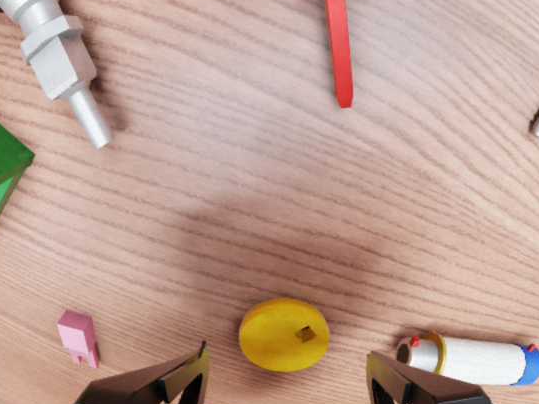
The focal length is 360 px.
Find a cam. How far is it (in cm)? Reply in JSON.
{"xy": [272, 350], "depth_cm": 19.8}
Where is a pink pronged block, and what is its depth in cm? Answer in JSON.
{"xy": [75, 326], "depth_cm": 18.9}
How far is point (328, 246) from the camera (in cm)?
17.6
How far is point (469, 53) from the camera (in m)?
0.13
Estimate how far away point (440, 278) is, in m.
0.19
